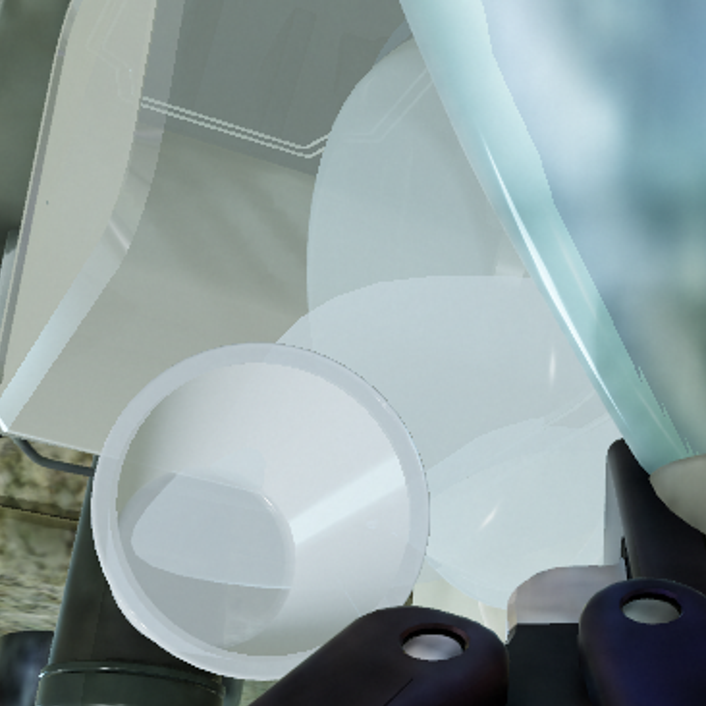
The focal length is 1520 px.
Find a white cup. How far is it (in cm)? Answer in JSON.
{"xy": [199, 548], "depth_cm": 42.7}
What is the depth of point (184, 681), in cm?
73.4
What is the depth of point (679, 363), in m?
0.149
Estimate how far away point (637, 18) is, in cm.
14.7
